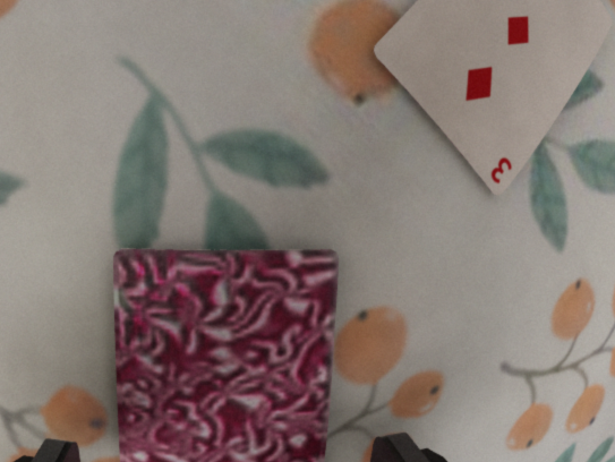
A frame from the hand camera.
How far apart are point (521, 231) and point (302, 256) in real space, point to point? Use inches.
2.7 in

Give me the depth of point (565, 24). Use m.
0.126 m

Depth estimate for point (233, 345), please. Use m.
0.114 m

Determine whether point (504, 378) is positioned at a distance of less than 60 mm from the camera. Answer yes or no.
no

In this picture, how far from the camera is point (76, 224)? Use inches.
4.1 in

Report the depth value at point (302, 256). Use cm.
11.4 cm

